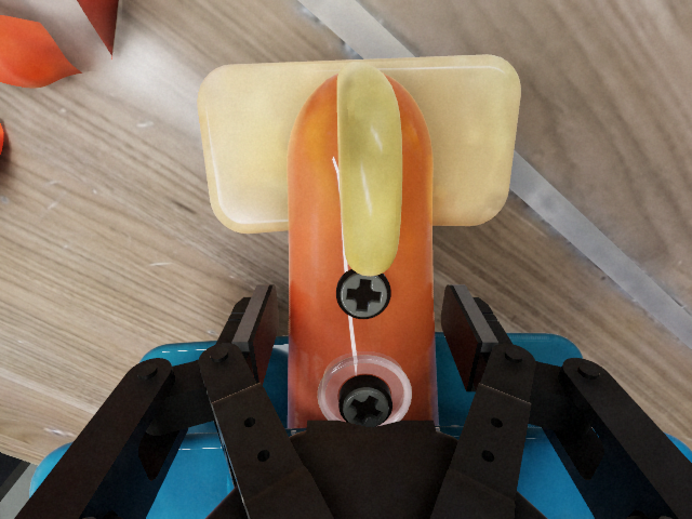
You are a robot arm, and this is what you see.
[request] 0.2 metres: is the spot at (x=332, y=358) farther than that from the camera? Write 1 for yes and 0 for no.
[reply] 0
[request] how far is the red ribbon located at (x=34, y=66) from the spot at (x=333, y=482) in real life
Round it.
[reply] Approximately 0.21 metres.
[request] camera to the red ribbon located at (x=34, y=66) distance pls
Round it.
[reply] Approximately 0.16 metres.
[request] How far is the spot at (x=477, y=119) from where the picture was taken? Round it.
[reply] Approximately 0.12 metres.
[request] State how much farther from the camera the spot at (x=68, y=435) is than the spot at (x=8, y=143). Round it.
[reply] Approximately 0.12 metres.
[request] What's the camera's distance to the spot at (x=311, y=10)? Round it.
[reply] Approximately 0.17 metres.
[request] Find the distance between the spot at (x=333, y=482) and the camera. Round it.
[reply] Approximately 0.07 metres.
